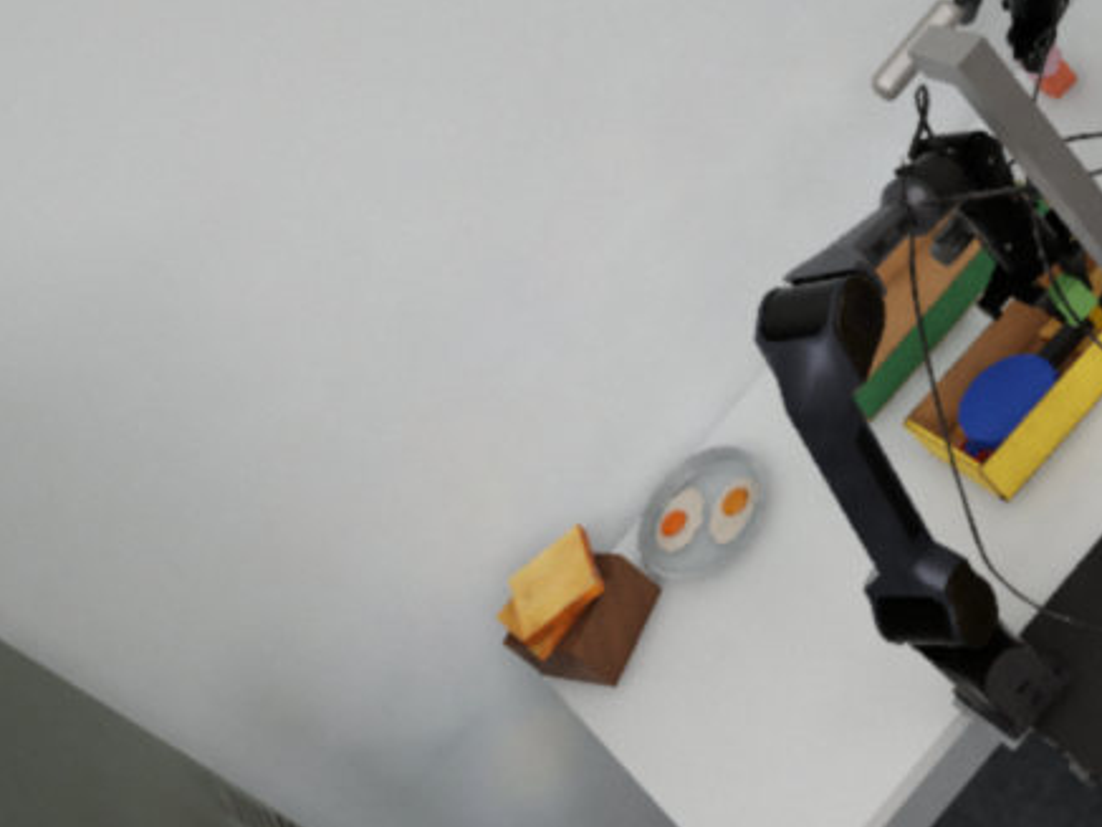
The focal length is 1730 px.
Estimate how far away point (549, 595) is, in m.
2.00
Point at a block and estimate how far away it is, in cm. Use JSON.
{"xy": [617, 608], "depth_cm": 199.3}
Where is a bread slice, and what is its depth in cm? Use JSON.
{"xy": [544, 585], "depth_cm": 201.3}
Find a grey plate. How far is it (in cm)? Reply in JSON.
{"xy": [711, 464], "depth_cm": 210.5}
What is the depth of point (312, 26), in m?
1.79
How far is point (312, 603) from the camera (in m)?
2.00
